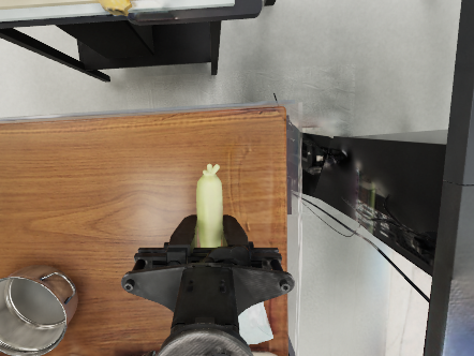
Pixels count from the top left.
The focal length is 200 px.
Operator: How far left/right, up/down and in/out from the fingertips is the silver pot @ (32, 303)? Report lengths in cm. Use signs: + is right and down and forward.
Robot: -22.2, +12.8, +4.8
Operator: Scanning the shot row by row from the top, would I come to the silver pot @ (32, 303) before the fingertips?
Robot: no
